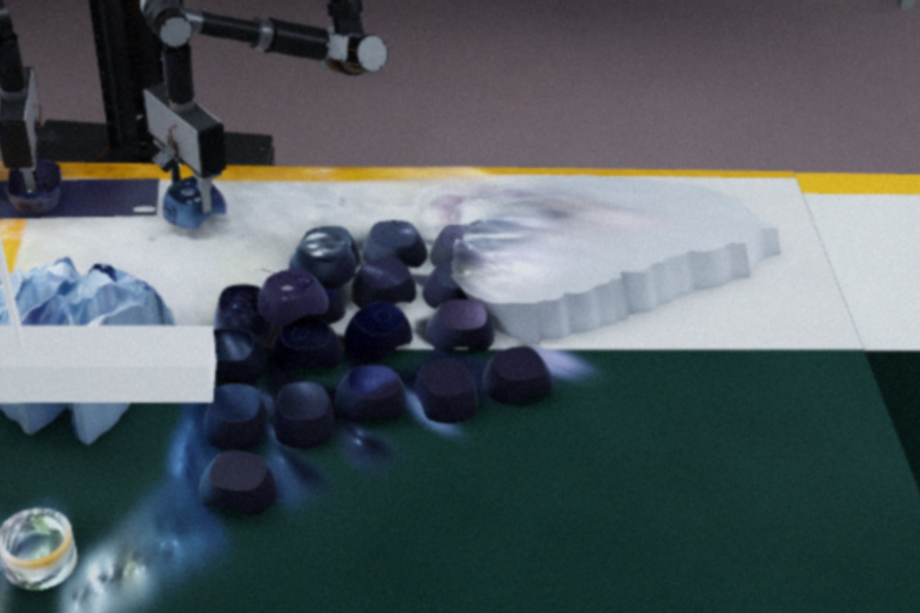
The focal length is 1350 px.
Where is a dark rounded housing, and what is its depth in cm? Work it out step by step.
Position in the image: (186, 194)
Endpoints: (163, 216), (218, 189)
Apparent size = √((218 − 163)² + (216 − 189)²) = 61 px
Actual size ≈ 9.8 cm
Distance = focal length × actual size / apparent size = 1350 × 9.8 / 61 = 216.9 cm
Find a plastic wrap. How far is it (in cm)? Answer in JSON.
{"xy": [687, 238], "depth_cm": 214.0}
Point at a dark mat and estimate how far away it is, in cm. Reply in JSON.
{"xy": [77, 191], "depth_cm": 222.9}
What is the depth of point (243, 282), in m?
2.10
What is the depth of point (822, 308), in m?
2.15
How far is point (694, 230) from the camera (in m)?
2.16
